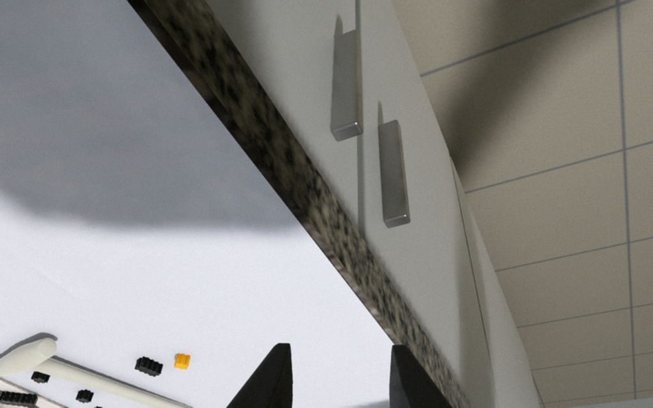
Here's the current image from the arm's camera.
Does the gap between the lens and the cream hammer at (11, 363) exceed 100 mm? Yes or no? Yes.
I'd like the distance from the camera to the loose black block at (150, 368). Roughly 269 mm.
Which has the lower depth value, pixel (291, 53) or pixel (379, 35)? Pretty sure it's pixel (291, 53).
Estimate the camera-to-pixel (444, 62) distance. Roughly 1056 mm from the viewpoint.
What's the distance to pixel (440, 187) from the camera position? I'd estimate 807 mm.
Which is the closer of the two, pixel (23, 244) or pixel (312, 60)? Pixel (23, 244) is closer to the camera.
